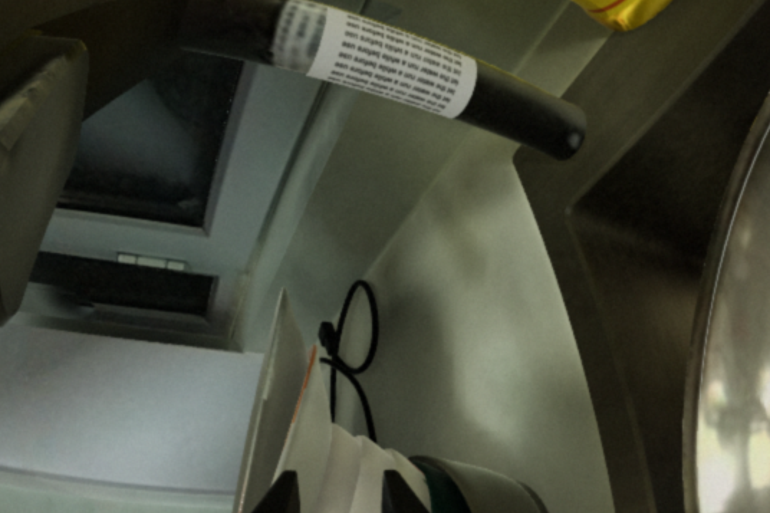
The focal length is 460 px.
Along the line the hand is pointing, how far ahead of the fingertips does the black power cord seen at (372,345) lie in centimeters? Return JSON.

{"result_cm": 34.2}

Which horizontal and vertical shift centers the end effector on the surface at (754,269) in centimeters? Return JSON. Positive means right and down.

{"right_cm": 17.5, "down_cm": -3.6}

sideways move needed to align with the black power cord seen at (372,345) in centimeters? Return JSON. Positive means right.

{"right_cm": 3.1}

